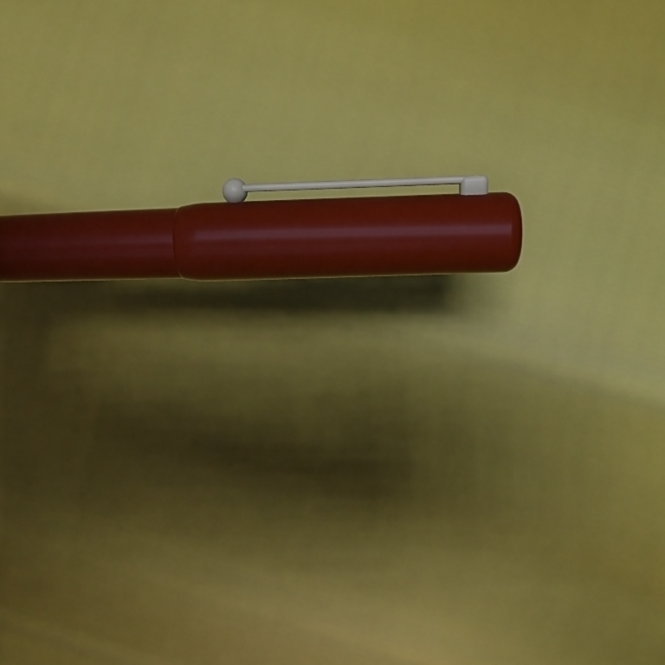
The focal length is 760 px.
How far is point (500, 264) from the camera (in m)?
0.136
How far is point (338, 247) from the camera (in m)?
0.135
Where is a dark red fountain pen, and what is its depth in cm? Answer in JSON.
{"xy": [35, 253], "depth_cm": 13.9}
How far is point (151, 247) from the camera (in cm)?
13.7
